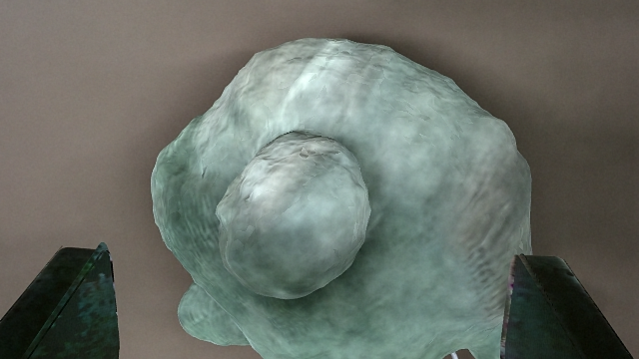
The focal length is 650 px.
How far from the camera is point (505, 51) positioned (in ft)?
0.59

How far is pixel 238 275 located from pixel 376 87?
0.05 m

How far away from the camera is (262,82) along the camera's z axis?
0.480 ft

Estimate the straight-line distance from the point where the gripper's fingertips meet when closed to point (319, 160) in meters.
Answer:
0.03

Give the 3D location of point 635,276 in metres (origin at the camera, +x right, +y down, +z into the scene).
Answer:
(0.100, 0.031, 0.205)

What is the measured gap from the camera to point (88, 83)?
0.18 m

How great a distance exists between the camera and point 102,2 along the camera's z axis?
17.5cm

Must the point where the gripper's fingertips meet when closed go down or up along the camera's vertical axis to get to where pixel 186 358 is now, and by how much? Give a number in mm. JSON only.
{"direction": "down", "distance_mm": 40}

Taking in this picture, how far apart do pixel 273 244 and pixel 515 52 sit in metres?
0.10

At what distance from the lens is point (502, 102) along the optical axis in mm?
185

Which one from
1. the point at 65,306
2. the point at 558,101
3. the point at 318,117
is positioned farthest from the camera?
the point at 558,101

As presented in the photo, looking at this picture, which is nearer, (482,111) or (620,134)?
(482,111)

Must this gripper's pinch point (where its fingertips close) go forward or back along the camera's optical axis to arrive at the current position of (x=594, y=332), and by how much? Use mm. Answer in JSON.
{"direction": "back", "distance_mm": 30}

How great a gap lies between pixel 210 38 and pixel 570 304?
0.13m

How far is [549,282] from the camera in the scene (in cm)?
9.0

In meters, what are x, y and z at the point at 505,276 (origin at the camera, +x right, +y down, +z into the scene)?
(0.042, 0.022, 0.147)

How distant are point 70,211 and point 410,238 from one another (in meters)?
0.11

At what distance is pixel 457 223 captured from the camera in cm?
13.9

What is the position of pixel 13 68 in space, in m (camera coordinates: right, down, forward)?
(-0.086, -0.031, 0.181)

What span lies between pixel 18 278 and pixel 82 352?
0.13 metres

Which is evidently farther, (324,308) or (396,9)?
(396,9)

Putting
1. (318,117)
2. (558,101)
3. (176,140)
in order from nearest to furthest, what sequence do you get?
(318,117) < (176,140) < (558,101)

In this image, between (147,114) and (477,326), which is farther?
(147,114)

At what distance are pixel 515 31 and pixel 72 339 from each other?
14.1 cm

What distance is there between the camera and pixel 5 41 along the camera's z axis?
0.18 meters

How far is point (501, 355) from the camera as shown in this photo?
0.11 m

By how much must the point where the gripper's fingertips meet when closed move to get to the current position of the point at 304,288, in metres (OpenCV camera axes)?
(-0.003, 0.001, 0.013)
